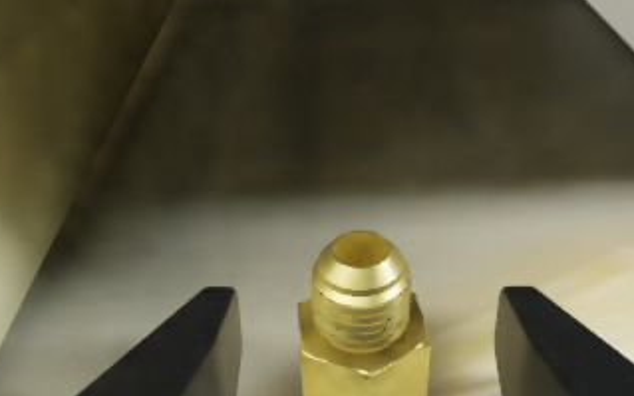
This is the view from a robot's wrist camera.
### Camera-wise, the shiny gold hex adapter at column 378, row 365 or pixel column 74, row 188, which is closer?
The shiny gold hex adapter at column 378, row 365

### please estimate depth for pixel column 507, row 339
8.2 cm

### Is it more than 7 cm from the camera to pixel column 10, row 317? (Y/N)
Y

